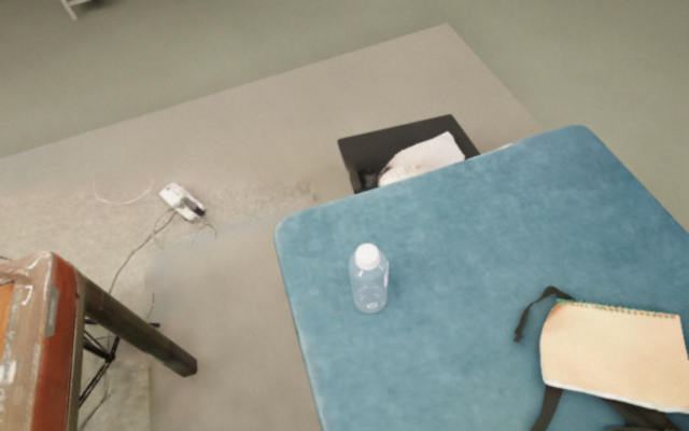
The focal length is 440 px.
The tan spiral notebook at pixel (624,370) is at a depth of 65 centimetres.
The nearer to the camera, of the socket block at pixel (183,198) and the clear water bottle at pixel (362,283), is the clear water bottle.
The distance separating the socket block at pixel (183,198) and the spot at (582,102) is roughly 192 centimetres.
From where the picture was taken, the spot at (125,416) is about 148 centimetres away.
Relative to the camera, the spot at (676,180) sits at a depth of 178 centimetres.
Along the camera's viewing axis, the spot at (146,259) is 183 centimetres out.
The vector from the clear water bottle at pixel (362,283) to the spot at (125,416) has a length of 127 centimetres.
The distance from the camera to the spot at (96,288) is 105 centimetres.
